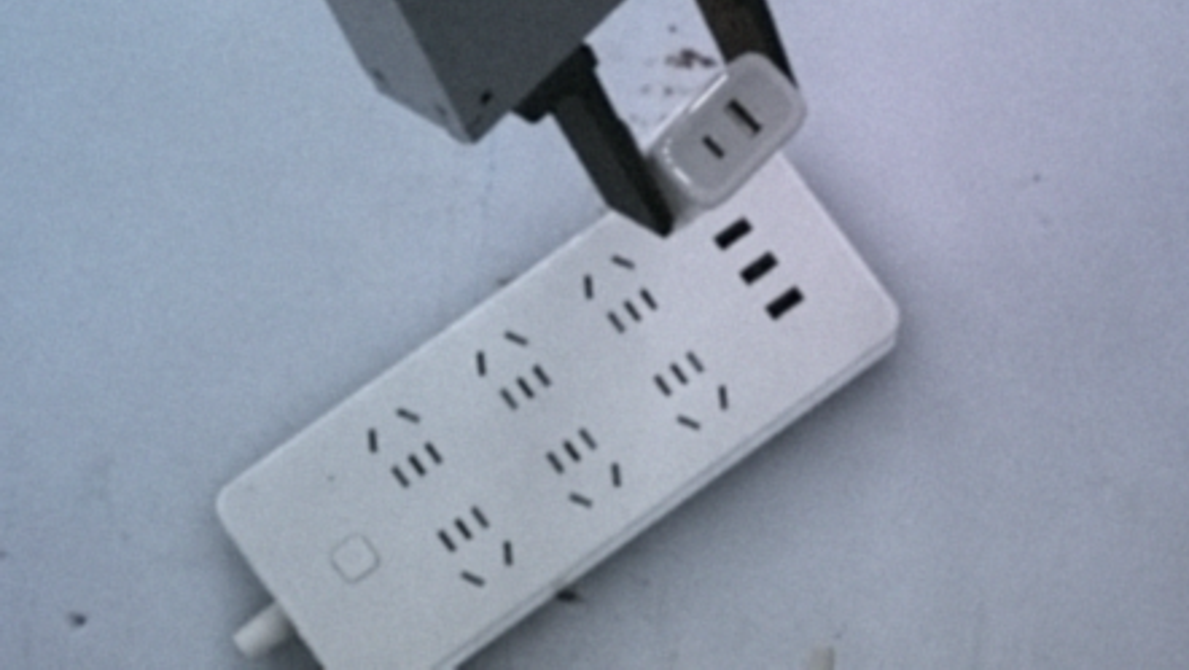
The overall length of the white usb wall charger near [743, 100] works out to 0.05 metres.
